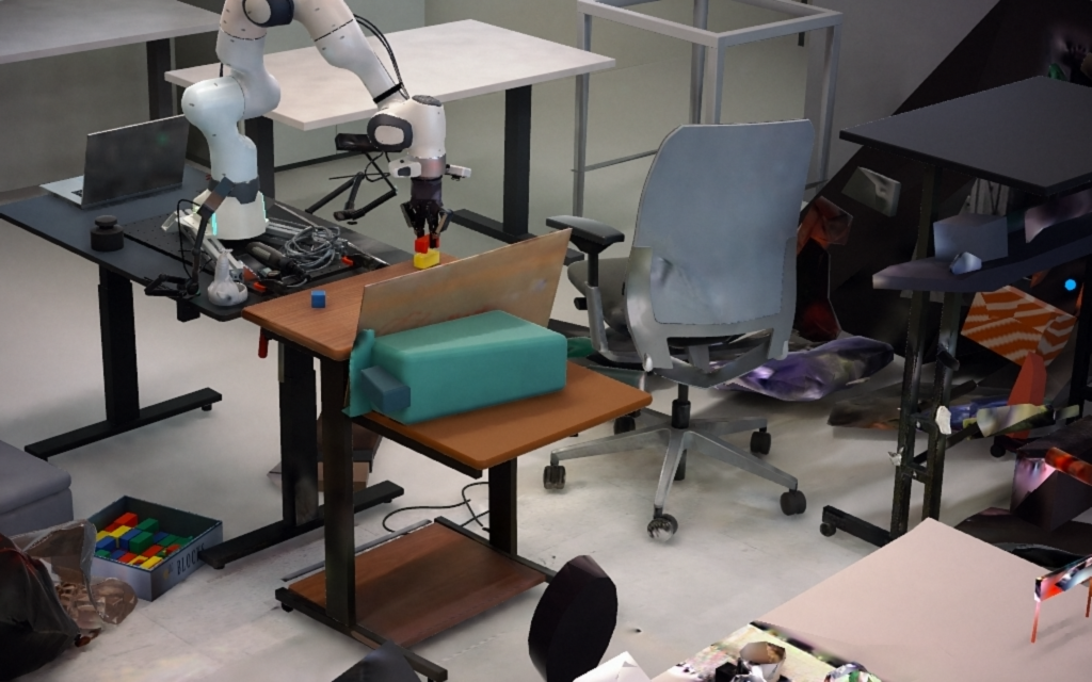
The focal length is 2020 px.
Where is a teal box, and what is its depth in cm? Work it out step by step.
Pixel: (412, 363)
Edges: (349, 383), (567, 350)
Size in the image = √((567 − 349)² + (383 − 350)²) = 220 px
True size ≈ 48.2 cm
Depth = focal length × true size ÷ size in the image = 2020 × 48.2 ÷ 220 = 442.6 cm
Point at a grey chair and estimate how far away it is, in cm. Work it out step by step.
Pixel: (736, 181)
Edges: (675, 532), (681, 124)
Size in the image = √((681 − 675)² + (532 − 124)²) = 408 px
True size ≈ 105.4 cm
Depth = focal length × true size ÷ size in the image = 2020 × 105.4 ÷ 408 = 521.8 cm
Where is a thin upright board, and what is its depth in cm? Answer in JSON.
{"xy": [520, 278], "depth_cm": 455.3}
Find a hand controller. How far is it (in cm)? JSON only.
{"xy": [230, 290], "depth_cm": 462.3}
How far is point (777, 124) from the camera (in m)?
4.85
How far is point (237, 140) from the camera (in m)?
4.83
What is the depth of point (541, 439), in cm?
422.4
